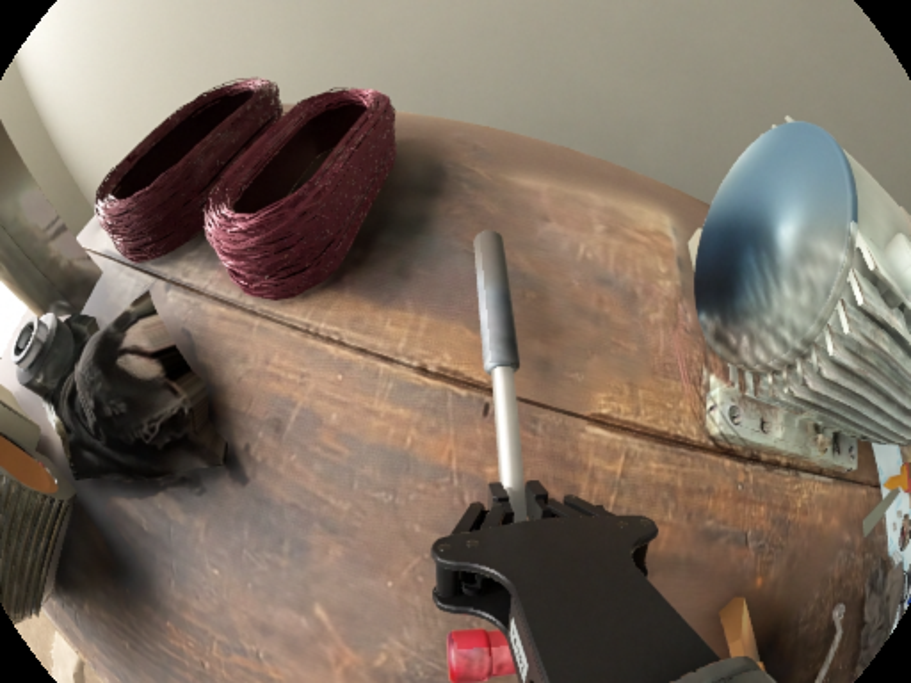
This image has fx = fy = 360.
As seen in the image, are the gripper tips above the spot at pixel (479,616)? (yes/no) Yes
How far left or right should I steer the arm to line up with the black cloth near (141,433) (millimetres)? Left: 242 millimetres
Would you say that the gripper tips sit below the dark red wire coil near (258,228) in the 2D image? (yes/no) Yes
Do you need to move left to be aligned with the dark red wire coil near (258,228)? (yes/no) Yes
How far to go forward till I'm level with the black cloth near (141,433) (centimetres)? Around 0.6 centimetres
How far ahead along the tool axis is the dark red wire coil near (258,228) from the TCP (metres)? Around 0.057 metres
